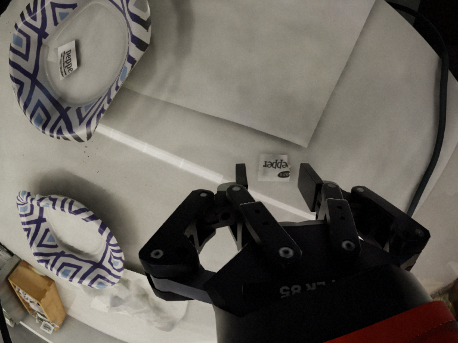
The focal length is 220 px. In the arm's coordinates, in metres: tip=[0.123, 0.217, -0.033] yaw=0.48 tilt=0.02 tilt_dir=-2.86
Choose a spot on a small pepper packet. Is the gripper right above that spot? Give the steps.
Small pepper packet: at (275, 162)
Where the gripper would land: (269, 167)
Gap right in the image ≈ 0.005 m
Gap up in the image ≈ 0.004 m
Image right, in the arm's axes = (cos(yaw), sin(yaw)) = (cos(0.48), sin(0.48)) = (0.887, 0.462)
Image up, in the arm's axes = (-sin(yaw), cos(yaw)) = (-0.462, 0.887)
Move = gap right * image right + gap up * image up = 0.005 * (0.887, 0.462) + 0.004 * (-0.462, 0.887) = (0.003, 0.006) m
Goal = tip + move = (0.123, 0.217) + (0.003, 0.006) = (0.126, 0.223) m
Distance to move = sqrt(0.003^2 + 0.006^2) = 0.007 m
Lined up (within 0.02 m)? 0.007 < 0.02, so yes
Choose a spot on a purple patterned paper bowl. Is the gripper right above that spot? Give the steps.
Purple patterned paper bowl: at (56, 223)
Where the gripper would land: (269, 167)
Gap right in the image ≈ -0.267 m
Gap up in the image ≈ -0.079 m
Image right, in the arm's axes = (cos(yaw), sin(yaw)) = (cos(0.48), sin(0.48)) = (0.887, 0.462)
Image up, in the arm's axes = (-sin(yaw), cos(yaw)) = (-0.462, 0.887)
Move = gap right * image right + gap up * image up = -0.267 * (0.887, 0.462) + (-0.079) * (-0.462, 0.887) = (-0.200, -0.193) m
Goal = tip + move = (0.123, 0.217) + (-0.200, -0.193) = (-0.077, 0.024) m
Distance to move = sqrt((-0.200)^2 + (-0.193)^2) = 0.278 m
Lined up (within 0.02 m)? 0.278 >= 0.02, so no
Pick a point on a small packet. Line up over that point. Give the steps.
Small packet: at (70, 64)
Where the gripper would land: (269, 167)
Gap right in the image ≈ -0.173 m
Gap up in the image ≈ 0.103 m
Image right, in the arm's axes = (cos(yaw), sin(yaw)) = (cos(0.48), sin(0.48)) = (0.887, 0.462)
Image up, in the arm's axes = (-sin(yaw), cos(yaw)) = (-0.462, 0.887)
Move = gap right * image right + gap up * image up = -0.173 * (0.887, 0.462) + 0.103 * (-0.462, 0.887) = (-0.201, 0.011) m
Goal = tip + move = (0.123, 0.217) + (-0.201, 0.011) = (-0.078, 0.228) m
Distance to move = sqrt((-0.201)^2 + 0.011^2) = 0.201 m
Lined up before moving (within 0.02 m)? 0.201 >= 0.02, so no
